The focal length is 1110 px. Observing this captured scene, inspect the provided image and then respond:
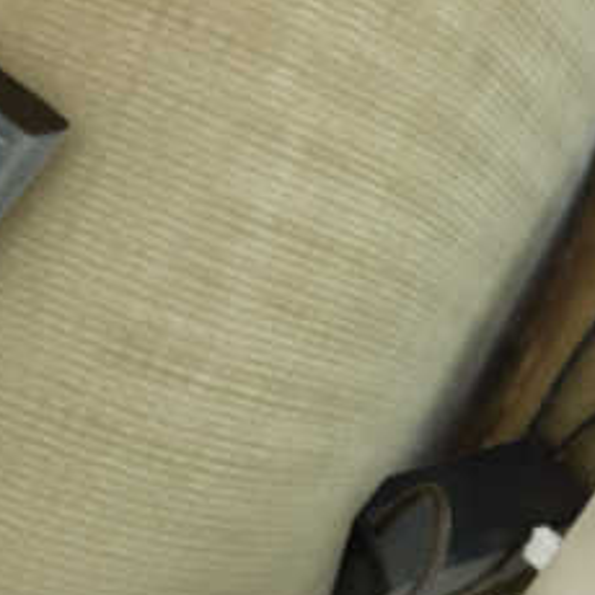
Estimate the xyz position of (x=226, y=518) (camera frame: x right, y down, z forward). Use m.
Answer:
(-0.023, 0.070, 0.361)

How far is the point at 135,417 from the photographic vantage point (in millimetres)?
333

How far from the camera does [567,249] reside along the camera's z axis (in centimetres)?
63.6

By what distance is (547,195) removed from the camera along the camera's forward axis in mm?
470

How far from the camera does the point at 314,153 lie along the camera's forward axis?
0.338m

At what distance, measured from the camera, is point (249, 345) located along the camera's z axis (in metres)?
0.344

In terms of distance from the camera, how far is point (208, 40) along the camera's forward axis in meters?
0.321

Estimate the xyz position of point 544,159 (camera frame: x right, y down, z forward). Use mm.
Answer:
(96, -55, 441)

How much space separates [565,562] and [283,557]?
0.109m

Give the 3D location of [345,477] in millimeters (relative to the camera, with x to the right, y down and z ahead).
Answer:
(16, 64, 411)

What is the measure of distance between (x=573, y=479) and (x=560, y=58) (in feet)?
0.623

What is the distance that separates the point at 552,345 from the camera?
1.717ft

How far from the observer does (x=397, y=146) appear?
354mm

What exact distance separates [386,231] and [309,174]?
39 mm

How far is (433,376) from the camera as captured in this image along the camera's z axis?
45.6 centimetres
